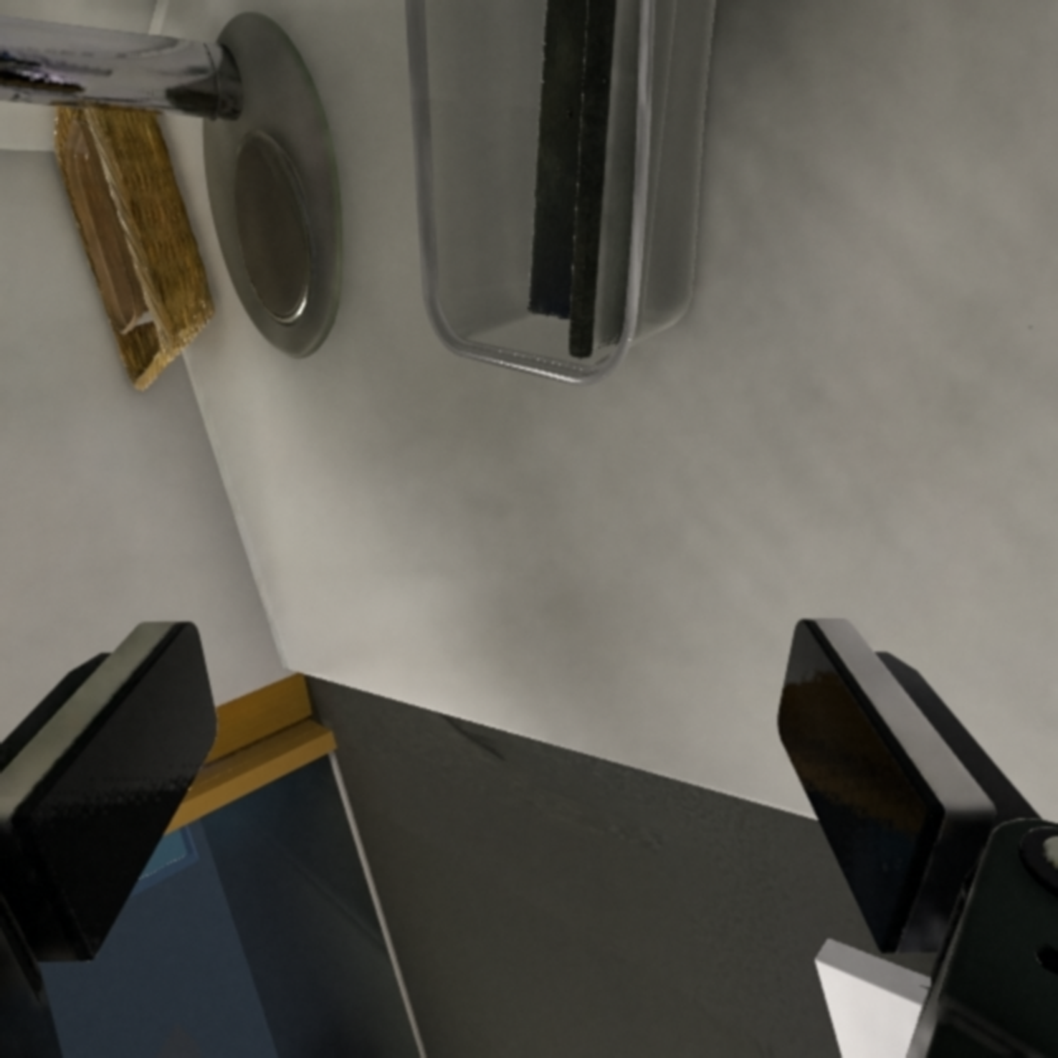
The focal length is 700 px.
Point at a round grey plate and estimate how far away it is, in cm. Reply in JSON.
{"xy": [257, 194], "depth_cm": 49.4}
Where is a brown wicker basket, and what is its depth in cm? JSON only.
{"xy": [176, 300], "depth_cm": 60.7}
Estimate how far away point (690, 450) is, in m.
0.28
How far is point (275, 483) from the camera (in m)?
0.66
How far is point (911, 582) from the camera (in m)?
0.23
